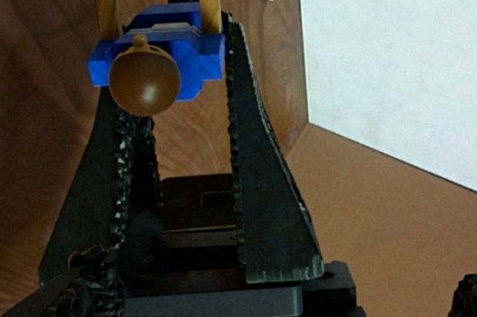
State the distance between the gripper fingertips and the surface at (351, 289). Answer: I'd put it at 76 mm.
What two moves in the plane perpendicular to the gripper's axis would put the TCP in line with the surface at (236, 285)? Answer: Shift 13 mm to the left and 38 mm down.
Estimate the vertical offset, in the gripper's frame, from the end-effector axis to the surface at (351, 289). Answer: For the arm to point straight at the surface at (351, 289), its up/down shift in the gripper's own frame is 51 mm down.
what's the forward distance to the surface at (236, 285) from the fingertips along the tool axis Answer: 40 mm ahead.
